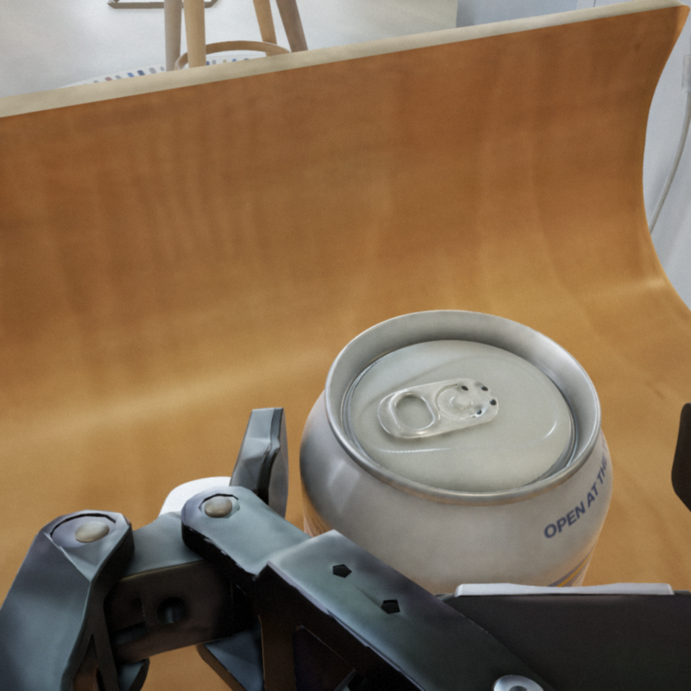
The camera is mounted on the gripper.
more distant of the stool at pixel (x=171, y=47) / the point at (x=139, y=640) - The stool at pixel (x=171, y=47)
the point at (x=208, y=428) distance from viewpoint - 28.4 centimetres
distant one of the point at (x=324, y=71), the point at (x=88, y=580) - The point at (x=324, y=71)
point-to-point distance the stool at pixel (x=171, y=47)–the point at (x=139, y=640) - 187.9 centimetres
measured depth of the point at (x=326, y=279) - 30.6 centimetres
